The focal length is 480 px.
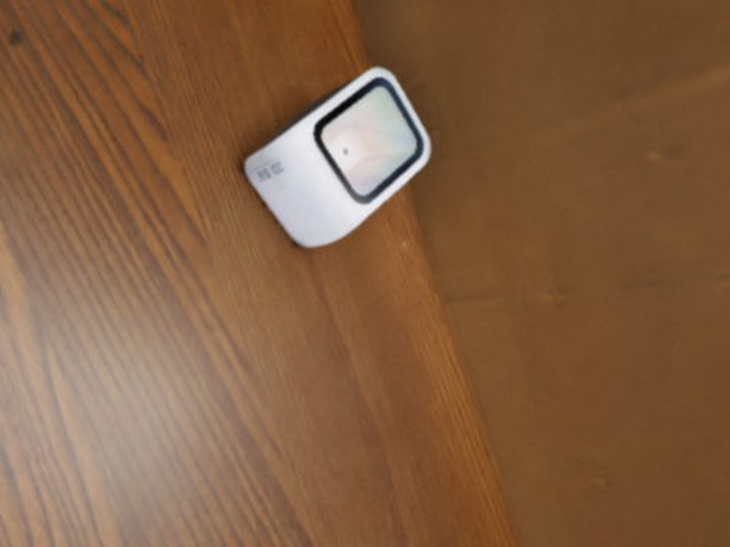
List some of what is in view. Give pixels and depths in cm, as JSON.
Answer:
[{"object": "white black scanner", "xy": [356, 175], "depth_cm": 40.0}]

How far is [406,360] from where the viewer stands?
48.4 centimetres

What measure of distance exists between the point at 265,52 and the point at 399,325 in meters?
0.281

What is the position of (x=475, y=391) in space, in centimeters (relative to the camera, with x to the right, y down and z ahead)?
(12.1, 13.2, 55.1)

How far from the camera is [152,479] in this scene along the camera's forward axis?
0.975 ft

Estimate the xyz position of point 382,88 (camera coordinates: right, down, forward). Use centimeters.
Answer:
(1.3, -14.4, 37.7)

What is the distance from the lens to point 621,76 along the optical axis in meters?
0.370

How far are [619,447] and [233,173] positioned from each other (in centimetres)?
41.9

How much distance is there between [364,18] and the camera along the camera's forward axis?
0.498 meters

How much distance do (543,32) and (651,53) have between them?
80mm

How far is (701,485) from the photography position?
425mm

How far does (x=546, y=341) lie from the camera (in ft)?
1.558

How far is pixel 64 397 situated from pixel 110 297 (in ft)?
0.212

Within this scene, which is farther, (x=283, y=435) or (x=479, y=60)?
(x=479, y=60)

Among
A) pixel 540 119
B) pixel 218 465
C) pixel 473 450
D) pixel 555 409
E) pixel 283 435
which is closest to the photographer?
pixel 218 465

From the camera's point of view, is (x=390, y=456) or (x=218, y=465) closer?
(x=218, y=465)

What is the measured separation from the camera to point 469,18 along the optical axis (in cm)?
42.9

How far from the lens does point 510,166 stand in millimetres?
445
